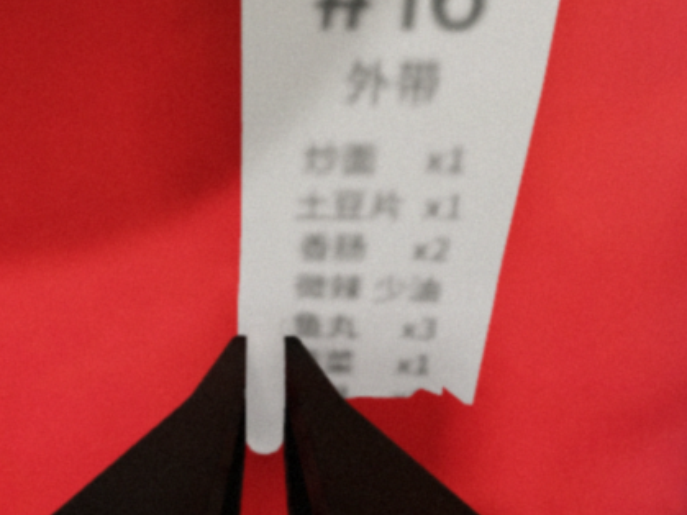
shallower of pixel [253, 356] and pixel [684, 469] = pixel [253, 356]
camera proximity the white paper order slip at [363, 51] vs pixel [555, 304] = the white paper order slip at [363, 51]
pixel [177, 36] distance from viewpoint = 9.2 cm
